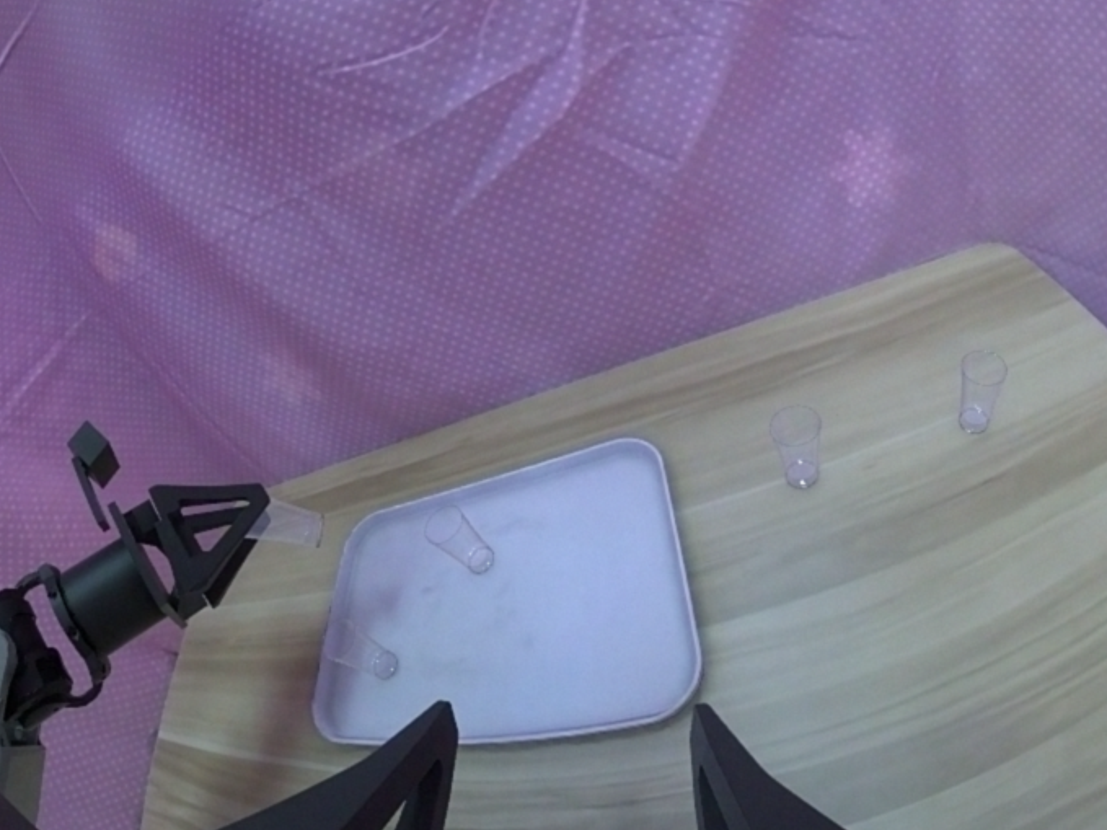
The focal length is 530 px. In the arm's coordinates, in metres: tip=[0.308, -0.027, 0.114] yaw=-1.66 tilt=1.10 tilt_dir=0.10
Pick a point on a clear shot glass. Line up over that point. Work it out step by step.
Clear shot glass: at (457, 525)
Where the gripper would land: (713, 778)
Gap right in the picture ~ -0.169 m
Gap up in the picture ~ 0.184 m
Picture right, in the arm's axes = (cos(yaw), sin(yaw)) = (cos(-1.66), sin(-1.66)) = (-0.089, -0.996)
Picture up, in the arm's axes = (-sin(yaw), cos(yaw)) = (0.996, -0.089)
Move = gap right * picture right + gap up * picture up = -0.169 * (-0.089, -0.996) + 0.184 * (0.996, -0.089) = (0.198, 0.152) m
New position = tip + move = (0.308, -0.027) + (0.198, 0.152) = (0.506, 0.125) m
Distance to move = sqrt(0.198**2 + 0.152**2) = 0.250 m
Lined up already (within 0.02 m)? 0.250 >= 0.02, so no
